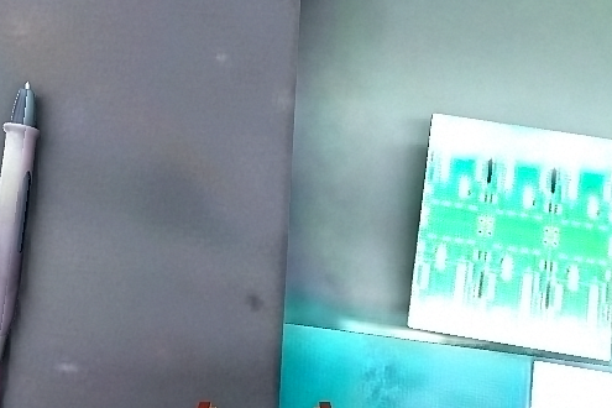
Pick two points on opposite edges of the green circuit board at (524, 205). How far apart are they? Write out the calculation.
Actual size ≈ 14.8 cm
Opposite edges: (508, 343), (533, 128)
Apparent size = √((533 - 508)² + (343 - 128)²) = 216 px
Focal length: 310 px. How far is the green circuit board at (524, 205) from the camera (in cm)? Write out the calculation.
Distance from the camera = focal length × actual size / apparent size = 310 × 14.8 / 216 = 21.2 cm
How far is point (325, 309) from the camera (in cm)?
23.8
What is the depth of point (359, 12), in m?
0.26
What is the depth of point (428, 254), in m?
0.21
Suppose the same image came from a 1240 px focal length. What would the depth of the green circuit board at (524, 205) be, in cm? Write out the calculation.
Distance from the camera = focal length × actual size / apparent size = 1240 × 14.8 / 216 = 85.0 cm
